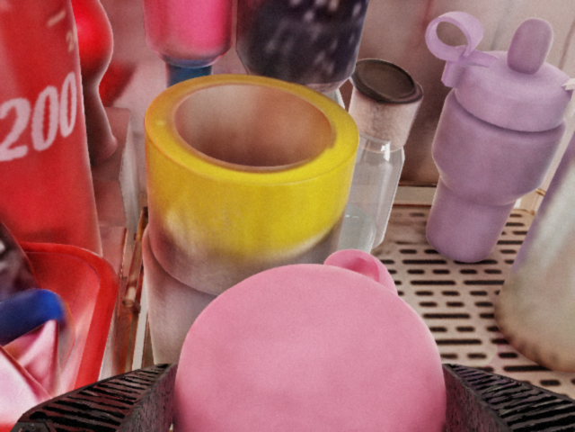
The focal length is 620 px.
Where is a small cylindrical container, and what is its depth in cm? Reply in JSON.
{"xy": [380, 110], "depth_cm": 44.2}
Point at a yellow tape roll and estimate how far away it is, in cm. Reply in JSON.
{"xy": [240, 208], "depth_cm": 27.3}
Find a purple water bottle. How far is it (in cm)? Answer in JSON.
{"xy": [484, 182], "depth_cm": 46.1}
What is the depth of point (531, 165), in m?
0.45
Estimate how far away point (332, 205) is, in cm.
29.7
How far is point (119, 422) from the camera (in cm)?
14.2
